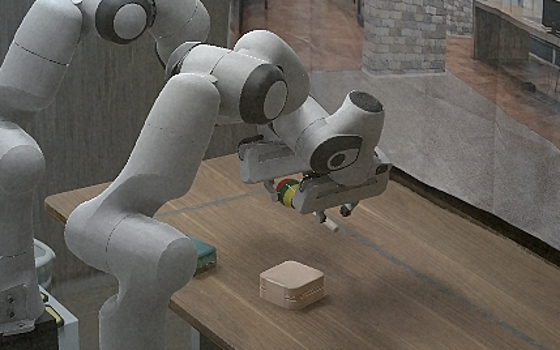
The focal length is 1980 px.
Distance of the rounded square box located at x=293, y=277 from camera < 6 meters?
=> Yes
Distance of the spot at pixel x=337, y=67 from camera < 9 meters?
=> Yes
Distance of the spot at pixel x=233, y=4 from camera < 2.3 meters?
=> No
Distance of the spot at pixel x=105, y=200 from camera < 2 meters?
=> No
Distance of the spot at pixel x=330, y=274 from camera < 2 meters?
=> No
